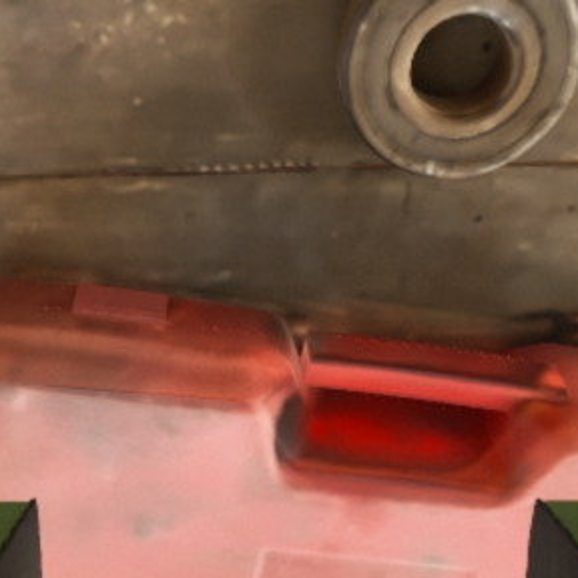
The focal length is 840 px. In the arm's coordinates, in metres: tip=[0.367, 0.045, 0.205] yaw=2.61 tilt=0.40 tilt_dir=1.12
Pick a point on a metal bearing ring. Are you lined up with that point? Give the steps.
Metal bearing ring: at (530, 79)
Spot straight below the gripper: (246, 63)
Gap right in the image ≈ 0.131 m
Gap up in the image ≈ 0.002 m
Image right, in the arm's axes = (cos(yaw), sin(yaw)) = (cos(2.61), sin(2.61)) = (-0.862, 0.507)
Image up, in the arm's axes = (-sin(yaw), cos(yaw)) = (-0.507, -0.862)
Move = gap right · image right + gap up · image up = 0.131 · (-0.862, 0.507) + 0.002 · (-0.507, -0.862) = (-0.114, 0.065) m
New position = tip + move = (0.367, 0.045) + (-0.114, 0.065) = (0.253, 0.110) m
Distance to move = √((-0.114)² + 0.065²) = 0.131 m
Lined up (within 0.02 m)? 0.131 ≥ 0.02, so no
